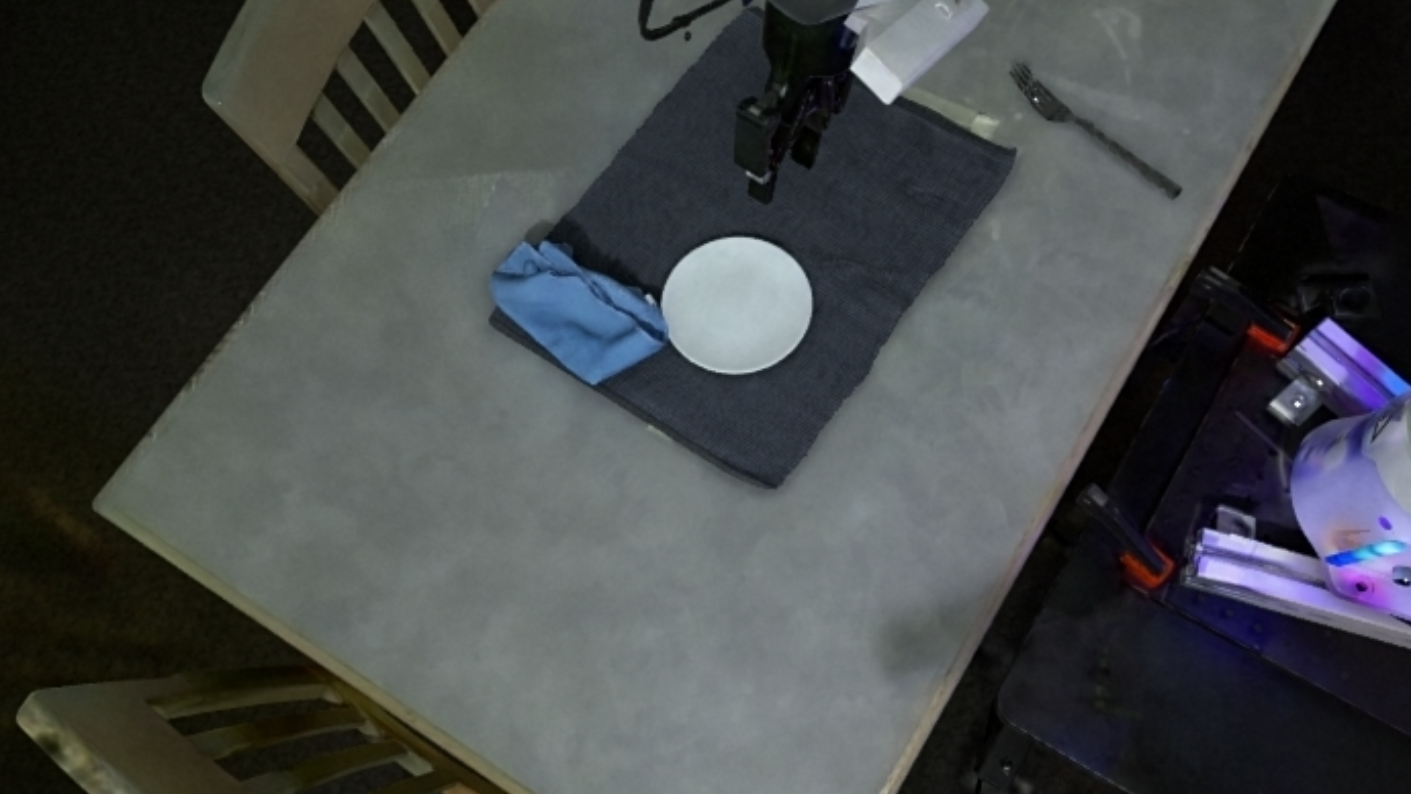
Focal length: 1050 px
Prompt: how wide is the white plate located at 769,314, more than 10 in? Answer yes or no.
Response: no

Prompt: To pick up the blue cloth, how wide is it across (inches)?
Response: approx. 3.5 in

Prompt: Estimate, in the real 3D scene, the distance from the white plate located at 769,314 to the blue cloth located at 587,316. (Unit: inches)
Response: approx. 6.6 in

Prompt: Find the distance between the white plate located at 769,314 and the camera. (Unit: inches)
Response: approx. 38.0 in

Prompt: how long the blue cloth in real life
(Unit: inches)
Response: approx. 6.3 in

